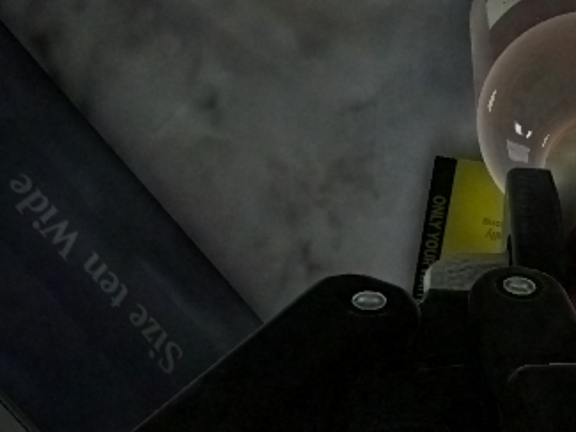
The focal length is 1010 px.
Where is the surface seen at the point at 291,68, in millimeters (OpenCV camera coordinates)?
(1, -45, 307)

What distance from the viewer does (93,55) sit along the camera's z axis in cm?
31.6

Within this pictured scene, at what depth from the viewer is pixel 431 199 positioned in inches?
12.45

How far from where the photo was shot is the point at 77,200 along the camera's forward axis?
0.293m

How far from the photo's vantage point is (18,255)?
0.256 metres

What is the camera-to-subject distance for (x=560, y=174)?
0.560 feet

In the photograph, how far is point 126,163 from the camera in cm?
33.0

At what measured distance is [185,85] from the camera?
1.034 ft

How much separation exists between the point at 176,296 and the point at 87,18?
0.290ft

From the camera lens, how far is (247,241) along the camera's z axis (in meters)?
0.336

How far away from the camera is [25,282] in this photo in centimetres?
25.3

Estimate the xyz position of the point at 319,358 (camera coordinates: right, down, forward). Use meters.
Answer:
(0.004, 0.015, 0.109)

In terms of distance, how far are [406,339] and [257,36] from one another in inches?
7.95

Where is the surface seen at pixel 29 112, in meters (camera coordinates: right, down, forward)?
(-0.074, -0.030, 0.298)
